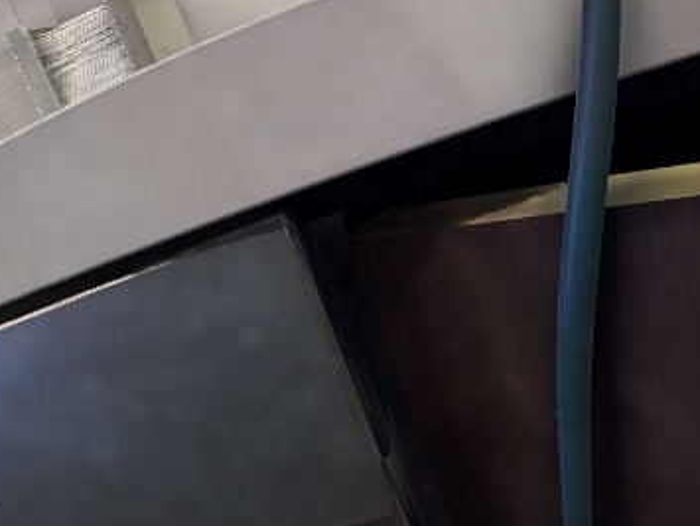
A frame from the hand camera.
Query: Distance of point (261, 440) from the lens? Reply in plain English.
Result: That's 0.158 m.
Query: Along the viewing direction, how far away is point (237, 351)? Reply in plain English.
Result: 0.153 m, roughly.
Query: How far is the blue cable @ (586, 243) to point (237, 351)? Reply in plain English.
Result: About 0.086 m, straight-line.
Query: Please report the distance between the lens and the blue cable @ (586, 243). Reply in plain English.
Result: I'd say 0.130 m.
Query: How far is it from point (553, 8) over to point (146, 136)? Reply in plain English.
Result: Best guess: 0.094 m.
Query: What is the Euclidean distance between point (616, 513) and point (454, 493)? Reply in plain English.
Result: Looks like 0.058 m.
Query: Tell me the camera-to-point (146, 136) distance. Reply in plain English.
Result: About 0.134 m from the camera.
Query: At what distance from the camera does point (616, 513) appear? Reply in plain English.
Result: That's 0.174 m.
